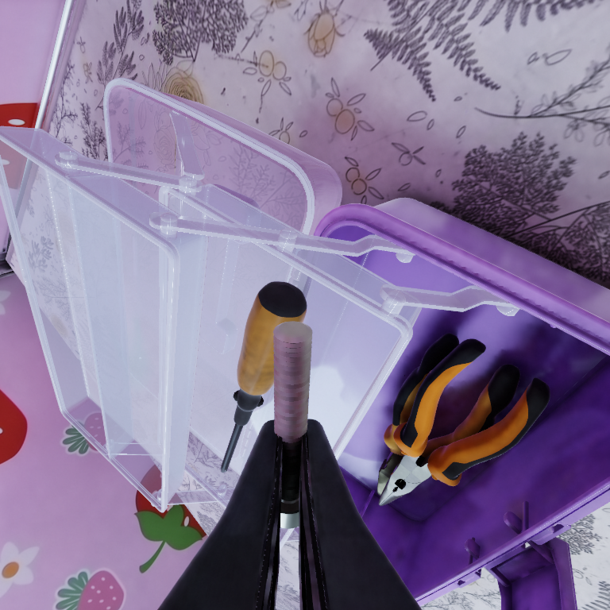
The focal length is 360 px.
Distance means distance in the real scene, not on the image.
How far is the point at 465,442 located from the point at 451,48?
209mm

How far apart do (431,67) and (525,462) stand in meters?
0.220

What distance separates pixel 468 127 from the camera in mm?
177

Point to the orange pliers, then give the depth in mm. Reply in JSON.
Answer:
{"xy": [482, 447], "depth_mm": 204}

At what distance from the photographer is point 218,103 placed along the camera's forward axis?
245 millimetres

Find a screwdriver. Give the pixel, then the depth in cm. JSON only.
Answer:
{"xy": [274, 307], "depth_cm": 16.1}

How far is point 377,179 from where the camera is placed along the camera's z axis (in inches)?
8.31

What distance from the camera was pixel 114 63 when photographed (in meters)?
0.278

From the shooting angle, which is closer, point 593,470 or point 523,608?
point 593,470

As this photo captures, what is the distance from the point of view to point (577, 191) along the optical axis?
0.166 metres

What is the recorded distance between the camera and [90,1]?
0.873 feet

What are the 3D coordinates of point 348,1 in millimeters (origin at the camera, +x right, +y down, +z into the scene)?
(22, -151, 181)

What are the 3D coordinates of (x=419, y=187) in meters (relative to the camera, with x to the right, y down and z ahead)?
(0.064, -0.065, 0.201)

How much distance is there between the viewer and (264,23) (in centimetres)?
20.6

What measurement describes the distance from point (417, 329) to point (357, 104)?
0.455 feet

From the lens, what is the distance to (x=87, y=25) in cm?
27.7

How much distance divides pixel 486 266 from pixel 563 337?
0.316ft

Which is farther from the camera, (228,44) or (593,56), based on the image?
(228,44)

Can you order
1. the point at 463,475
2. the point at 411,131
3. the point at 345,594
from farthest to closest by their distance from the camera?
the point at 463,475 > the point at 411,131 > the point at 345,594
